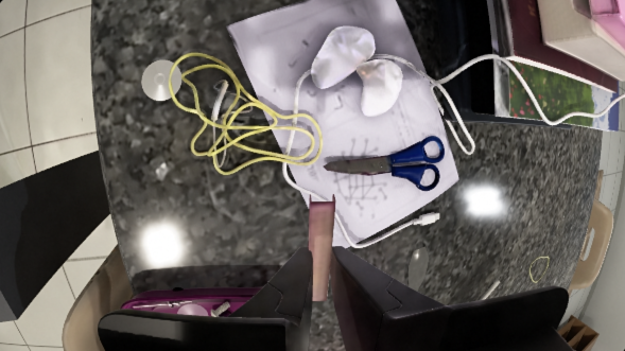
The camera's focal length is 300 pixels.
Prompt: Ignoring left-right and up-down, how far ahead of the fingers along the gripper's axis is the black laptop located at (455, 34), in cm? Round it.
Response: 16 cm

Prompt: how far to strafe and how far to raise or lower to aim at the black laptop located at (455, 34)
In cm, please. Round it.
Response: 14 cm right; 13 cm up

Prompt: Still short of the blue handled scissors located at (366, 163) after the jaws advance 40 cm straight ahead? True or false?
Response: False

Prompt: hmm, the blue handled scissors... left of my hand or right?
Response: Right

